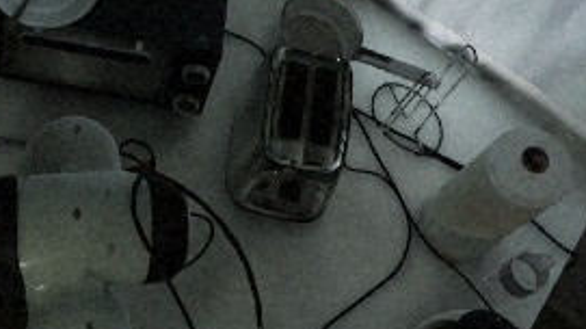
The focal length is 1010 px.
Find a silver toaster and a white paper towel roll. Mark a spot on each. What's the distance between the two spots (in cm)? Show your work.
Silver toaster: pixel (301, 133), depth ≈ 157.4 cm
White paper towel roll: pixel (515, 193), depth ≈ 147.3 cm
Difference in the image plane ≈ 31.3 cm
Depth difference = 157.4 - 147.3 = 10.1 cm
Distance = sqrt(difference in the image plane^2 + depth difference^2) = sqrt(31.3^2 + 10.1^2) = 32.9 cm
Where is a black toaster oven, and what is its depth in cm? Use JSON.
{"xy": [87, 55], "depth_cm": 156.4}
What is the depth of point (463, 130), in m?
1.834
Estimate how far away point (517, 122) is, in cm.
186.0
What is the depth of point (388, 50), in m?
1.884
